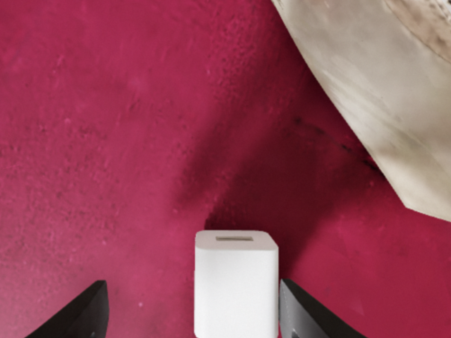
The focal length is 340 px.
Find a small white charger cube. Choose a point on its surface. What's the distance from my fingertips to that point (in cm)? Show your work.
Where the fingertips would meet: at (194, 294), depth ≈ 10.9 cm
Small white charger cube: at (245, 308), depth ≈ 10.5 cm
Forward = object depth - fingertip depth = 10.5 - 10.9 = -0.4 cm
Right of the fingertips ≈ 1.6 cm
Down from the fingertips ≈ 0.3 cm
Distance = sqrt(forward^2 + right^2 + down^2) = sqrt((-0.4)^2 + 1.6^2 + 0.3^2) = 1.7 cm
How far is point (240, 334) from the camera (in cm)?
10.5
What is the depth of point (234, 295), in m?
0.10
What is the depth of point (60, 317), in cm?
8.0
